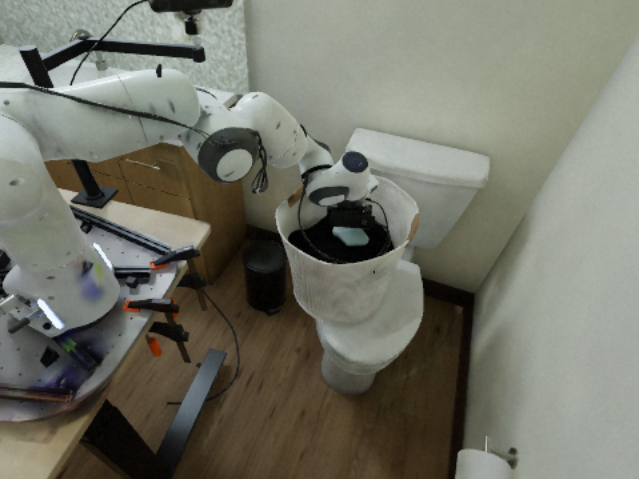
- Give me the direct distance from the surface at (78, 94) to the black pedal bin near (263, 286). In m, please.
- About 1.18 m
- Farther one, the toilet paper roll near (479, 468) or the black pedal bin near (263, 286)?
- The black pedal bin
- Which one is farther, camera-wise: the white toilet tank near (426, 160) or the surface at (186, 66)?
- The surface at (186, 66)
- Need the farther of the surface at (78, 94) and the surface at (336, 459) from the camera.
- The surface at (336, 459)
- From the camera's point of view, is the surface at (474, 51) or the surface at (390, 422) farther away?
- The surface at (390, 422)
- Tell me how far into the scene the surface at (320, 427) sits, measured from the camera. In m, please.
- About 1.38 m
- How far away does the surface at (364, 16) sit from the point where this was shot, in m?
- About 1.19 m
